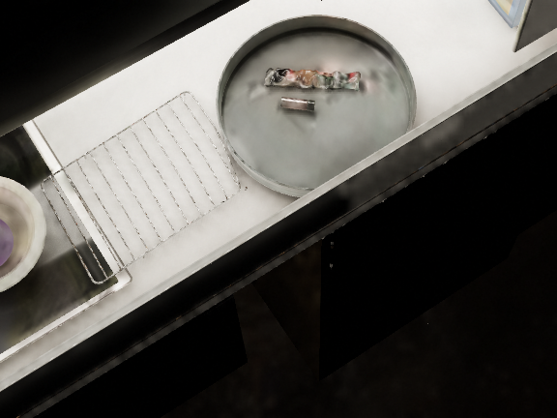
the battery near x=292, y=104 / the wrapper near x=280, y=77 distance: 0.05 m.
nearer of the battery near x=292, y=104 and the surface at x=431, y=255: The battery near x=292, y=104.
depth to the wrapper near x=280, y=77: 1.42 m.
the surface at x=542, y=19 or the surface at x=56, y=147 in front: The surface at x=542, y=19.
